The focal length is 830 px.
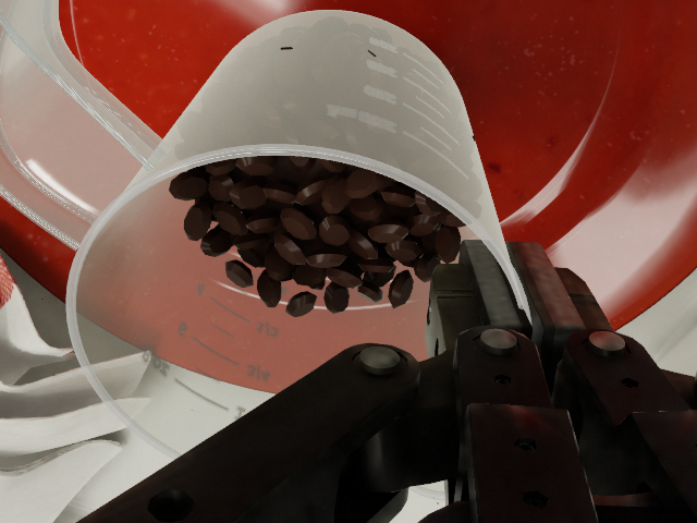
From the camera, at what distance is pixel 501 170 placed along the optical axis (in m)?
0.265

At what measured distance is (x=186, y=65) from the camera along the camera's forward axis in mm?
252

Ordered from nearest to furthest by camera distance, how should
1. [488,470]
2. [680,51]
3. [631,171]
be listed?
[488,470] < [680,51] < [631,171]

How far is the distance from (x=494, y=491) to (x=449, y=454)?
1.37 inches

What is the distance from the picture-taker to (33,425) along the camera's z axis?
0.867 feet

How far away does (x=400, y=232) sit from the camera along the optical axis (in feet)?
0.618

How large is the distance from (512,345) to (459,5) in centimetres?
14.2

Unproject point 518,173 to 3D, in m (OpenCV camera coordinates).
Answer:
(0.055, -0.028, 0.266)

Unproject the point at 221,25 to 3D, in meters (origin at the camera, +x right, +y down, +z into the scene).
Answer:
(-0.037, -0.070, 0.244)

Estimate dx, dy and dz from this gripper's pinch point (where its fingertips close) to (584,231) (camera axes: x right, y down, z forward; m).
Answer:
(0.046, -0.014, 0.095)

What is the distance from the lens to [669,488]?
92mm

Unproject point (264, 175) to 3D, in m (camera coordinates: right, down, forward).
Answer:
(-0.020, -0.020, 0.193)

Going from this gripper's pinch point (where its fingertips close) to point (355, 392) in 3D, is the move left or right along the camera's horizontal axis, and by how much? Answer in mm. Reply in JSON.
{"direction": "left", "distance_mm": 28}

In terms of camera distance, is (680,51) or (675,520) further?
(680,51)

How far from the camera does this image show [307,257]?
0.196 m

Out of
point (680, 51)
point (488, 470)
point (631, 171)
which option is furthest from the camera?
point (631, 171)

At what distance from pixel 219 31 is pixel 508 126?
9.2 centimetres

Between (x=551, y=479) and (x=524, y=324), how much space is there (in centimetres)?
4.6

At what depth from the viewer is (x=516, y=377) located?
0.381 feet

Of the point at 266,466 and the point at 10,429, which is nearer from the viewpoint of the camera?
the point at 266,466

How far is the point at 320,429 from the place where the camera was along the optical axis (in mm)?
105

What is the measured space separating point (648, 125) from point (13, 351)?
0.213m

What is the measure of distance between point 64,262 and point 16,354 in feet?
0.114

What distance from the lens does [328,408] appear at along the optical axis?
0.109 metres

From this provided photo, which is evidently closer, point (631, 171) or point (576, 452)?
point (576, 452)

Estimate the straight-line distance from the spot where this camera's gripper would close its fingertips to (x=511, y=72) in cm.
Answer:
9.9

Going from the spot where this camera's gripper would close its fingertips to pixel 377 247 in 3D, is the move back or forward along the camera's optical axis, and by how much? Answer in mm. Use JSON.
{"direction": "forward", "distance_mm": 28}
